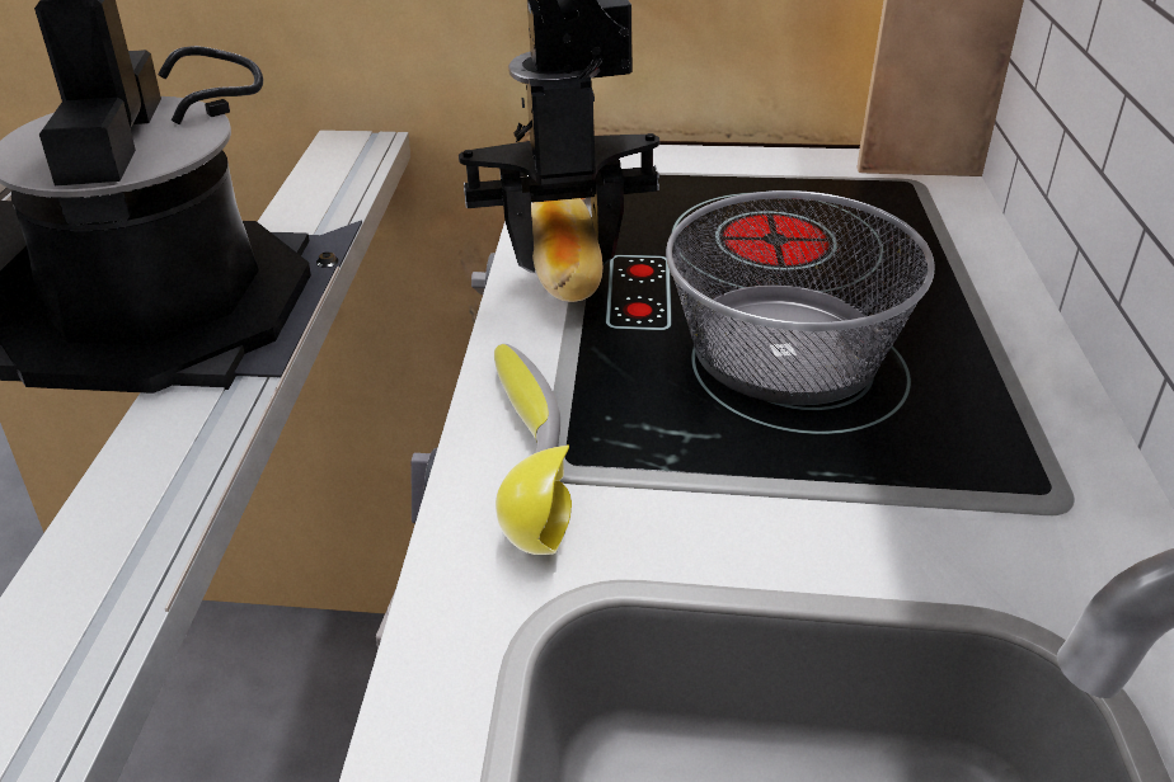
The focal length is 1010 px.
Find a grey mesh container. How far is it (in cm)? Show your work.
Pixel: (797, 326)
Opposite edges: (680, 297), (921, 297)
Apparent size = 921 - 680 = 241 px
True size ~ 10.1 cm
Depth = focal length * true size / apparent size = 1010 * 10.1 / 241 = 42.3 cm
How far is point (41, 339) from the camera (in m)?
0.499
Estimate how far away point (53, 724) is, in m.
0.330
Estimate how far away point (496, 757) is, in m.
0.316
